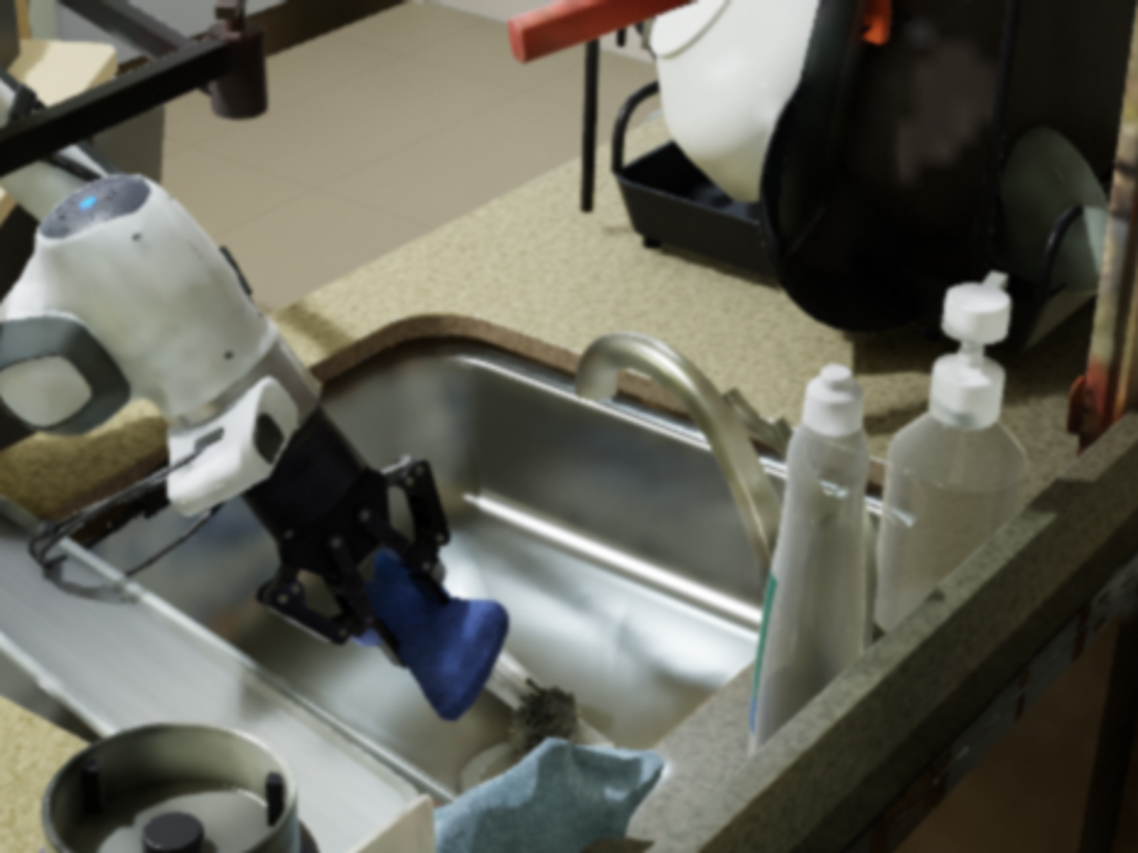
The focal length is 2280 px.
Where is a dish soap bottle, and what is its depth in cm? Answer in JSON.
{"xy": [827, 625], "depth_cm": 114.8}
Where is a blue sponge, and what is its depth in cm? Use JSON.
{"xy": [428, 645], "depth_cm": 142.8}
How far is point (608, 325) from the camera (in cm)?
169.3
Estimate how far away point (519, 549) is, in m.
1.710
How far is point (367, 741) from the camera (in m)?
1.237
